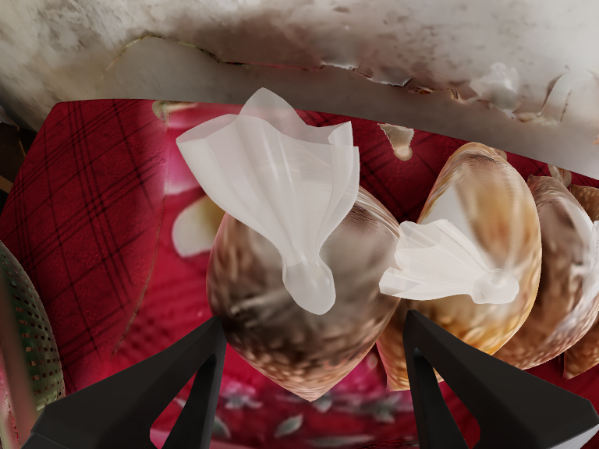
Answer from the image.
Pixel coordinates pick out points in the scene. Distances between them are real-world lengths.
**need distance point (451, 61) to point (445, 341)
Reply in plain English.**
Looks like 13.0 in.

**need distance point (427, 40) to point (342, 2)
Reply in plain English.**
Looks like 4.0 in.

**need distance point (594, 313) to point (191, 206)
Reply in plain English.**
Looks like 9.8 in.

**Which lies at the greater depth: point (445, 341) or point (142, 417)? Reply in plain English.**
Point (445, 341) is the farther one.

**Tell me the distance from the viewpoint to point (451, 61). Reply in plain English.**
That's 11.3 in.

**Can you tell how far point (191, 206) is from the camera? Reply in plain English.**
7.6 in or so.

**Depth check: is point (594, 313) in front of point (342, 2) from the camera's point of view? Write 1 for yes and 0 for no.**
1

